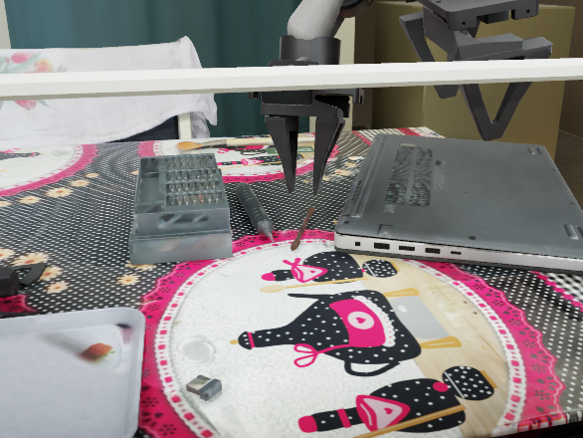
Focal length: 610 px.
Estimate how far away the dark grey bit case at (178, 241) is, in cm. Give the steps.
True size ≈ 8.8 cm
Edge pixels: (128, 244), (231, 238)
Apparent size = √((231 - 128)² + (244 - 238)²) = 103 px
Depth = focal length · true size / apparent size = 610 · 8.8 / 103 = 52.1 cm
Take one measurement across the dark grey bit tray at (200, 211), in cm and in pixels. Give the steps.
True size ≈ 9.0 cm
Edge pixels: (135, 197), (223, 189)
Apparent size = √((223 - 135)² + (197 - 189)²) = 88 px
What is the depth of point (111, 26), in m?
1.844
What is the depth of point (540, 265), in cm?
51.4
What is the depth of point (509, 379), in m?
0.381
